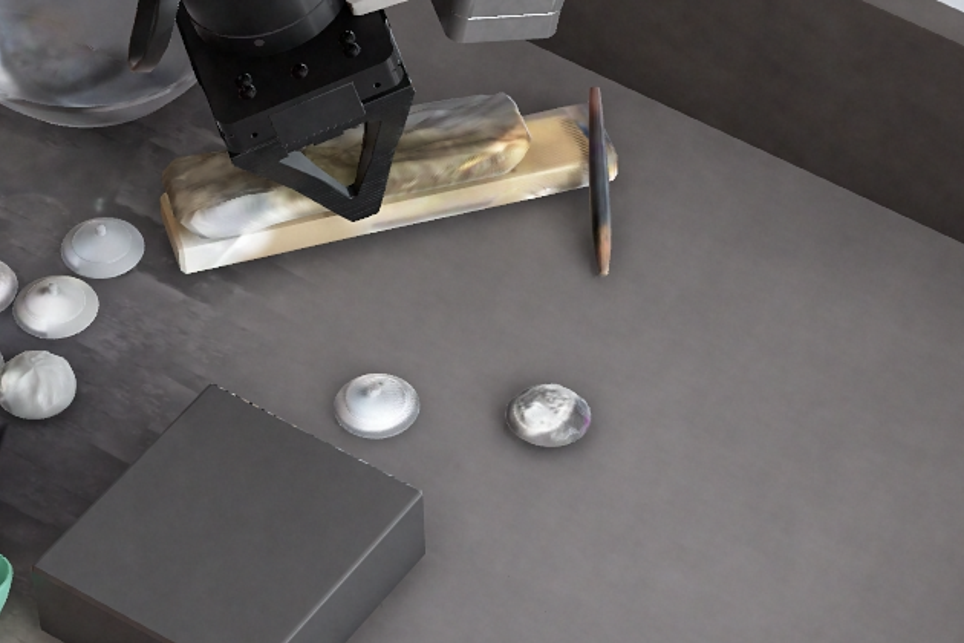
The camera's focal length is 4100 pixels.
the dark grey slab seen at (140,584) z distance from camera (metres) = 1.35
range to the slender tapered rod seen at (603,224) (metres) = 1.49
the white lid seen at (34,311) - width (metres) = 0.03
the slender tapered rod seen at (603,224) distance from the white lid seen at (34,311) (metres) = 0.21
